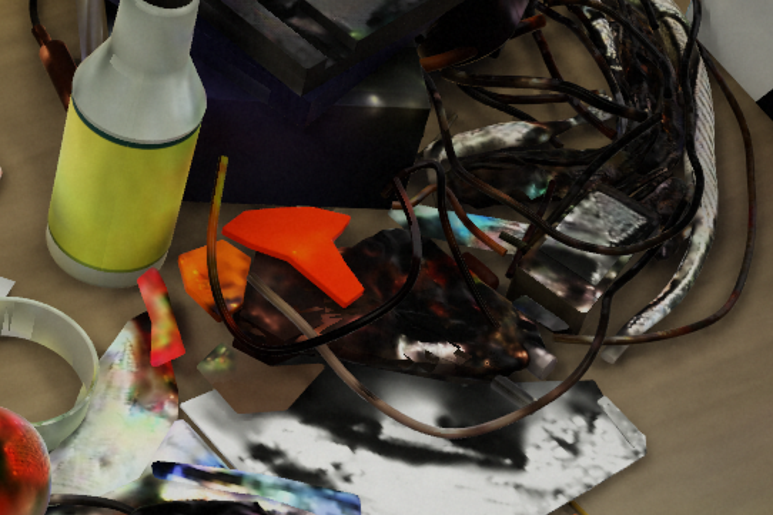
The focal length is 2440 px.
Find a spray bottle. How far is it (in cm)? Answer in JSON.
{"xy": [140, 144], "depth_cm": 123.0}
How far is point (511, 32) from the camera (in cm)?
146.0
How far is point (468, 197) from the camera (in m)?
1.390
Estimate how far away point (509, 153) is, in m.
1.418
